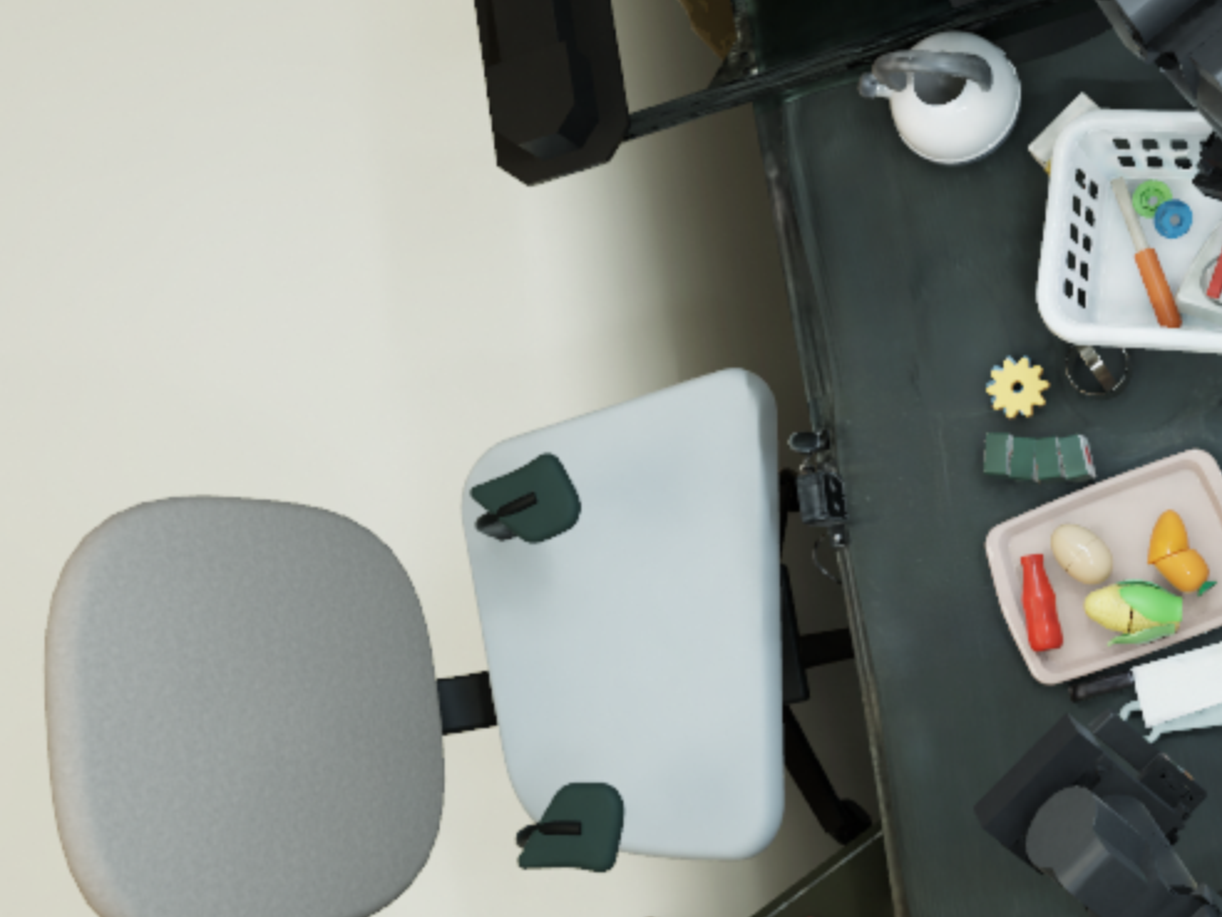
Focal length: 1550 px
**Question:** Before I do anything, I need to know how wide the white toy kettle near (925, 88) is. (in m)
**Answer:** ~0.12 m

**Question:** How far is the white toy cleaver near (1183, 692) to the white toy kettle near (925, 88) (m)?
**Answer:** ~0.61 m

